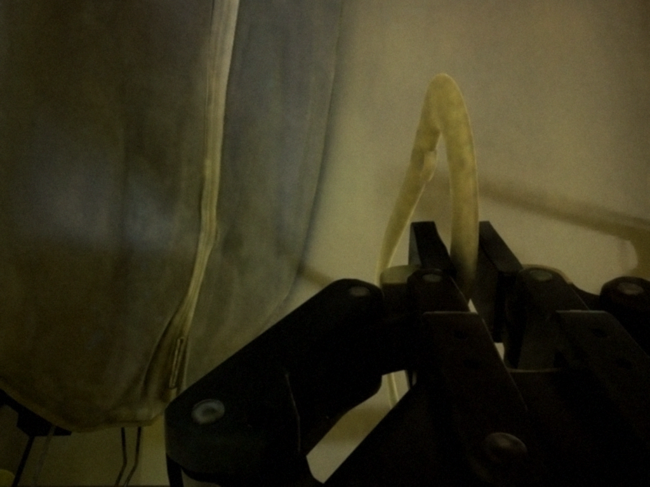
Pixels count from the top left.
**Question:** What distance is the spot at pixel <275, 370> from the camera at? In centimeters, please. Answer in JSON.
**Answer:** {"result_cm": 9.6}

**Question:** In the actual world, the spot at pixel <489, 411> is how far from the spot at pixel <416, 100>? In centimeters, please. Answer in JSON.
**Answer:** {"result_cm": 60.2}

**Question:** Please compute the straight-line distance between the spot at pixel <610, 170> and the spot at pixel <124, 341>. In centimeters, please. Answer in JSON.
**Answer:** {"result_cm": 52.4}

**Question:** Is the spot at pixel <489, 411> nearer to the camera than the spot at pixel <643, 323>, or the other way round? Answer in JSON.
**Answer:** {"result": "spot at pixel <489, 411>"}

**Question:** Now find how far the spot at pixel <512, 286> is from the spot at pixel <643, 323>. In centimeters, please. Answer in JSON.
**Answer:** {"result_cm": 3.0}

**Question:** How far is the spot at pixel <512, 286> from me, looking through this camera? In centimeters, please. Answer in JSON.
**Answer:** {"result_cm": 13.6}

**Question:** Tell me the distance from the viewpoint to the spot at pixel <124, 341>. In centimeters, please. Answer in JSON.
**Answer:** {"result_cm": 31.9}

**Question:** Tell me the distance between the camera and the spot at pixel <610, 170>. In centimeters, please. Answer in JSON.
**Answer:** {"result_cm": 58.2}

